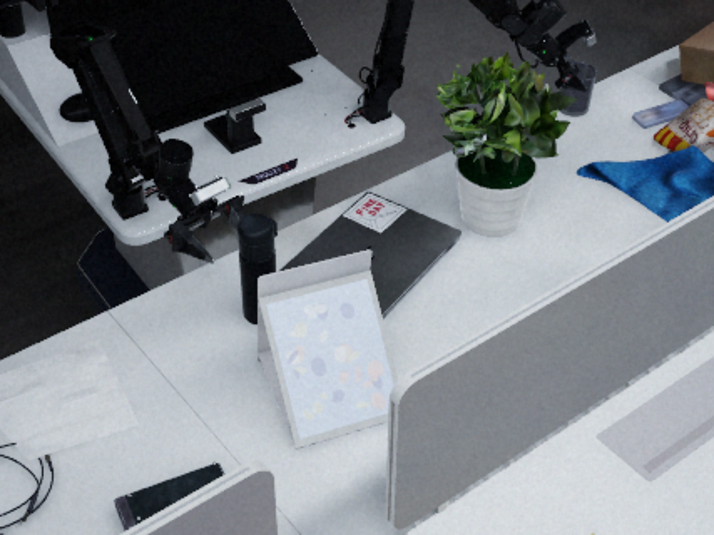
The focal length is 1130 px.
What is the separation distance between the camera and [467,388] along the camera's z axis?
1.577m

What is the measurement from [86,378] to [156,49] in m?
0.926

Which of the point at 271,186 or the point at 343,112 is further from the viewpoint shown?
the point at 343,112

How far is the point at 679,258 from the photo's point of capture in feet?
5.840

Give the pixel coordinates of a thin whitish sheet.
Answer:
(86, 410)

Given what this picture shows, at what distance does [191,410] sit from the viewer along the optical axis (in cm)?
188.4

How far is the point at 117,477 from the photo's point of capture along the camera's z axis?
1.779 meters

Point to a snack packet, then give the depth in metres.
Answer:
(706, 121), 2.417 metres

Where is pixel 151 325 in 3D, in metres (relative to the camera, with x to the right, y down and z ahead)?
(-0.372, 0.104, 2.034)

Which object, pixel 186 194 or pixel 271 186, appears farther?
pixel 271 186

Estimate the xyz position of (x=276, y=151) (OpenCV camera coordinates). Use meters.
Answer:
(-0.173, -0.251, 2.430)

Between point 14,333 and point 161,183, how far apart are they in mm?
1208

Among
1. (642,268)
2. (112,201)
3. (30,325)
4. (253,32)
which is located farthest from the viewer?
(30,325)

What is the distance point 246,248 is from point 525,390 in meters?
0.540

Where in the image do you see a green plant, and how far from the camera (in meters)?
[532,116], 2.052 meters

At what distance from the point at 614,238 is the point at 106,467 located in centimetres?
107.9

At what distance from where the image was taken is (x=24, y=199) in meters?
3.492

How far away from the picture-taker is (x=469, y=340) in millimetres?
1536

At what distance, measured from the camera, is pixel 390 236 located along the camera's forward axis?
219.1 cm

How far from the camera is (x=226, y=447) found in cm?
182.7
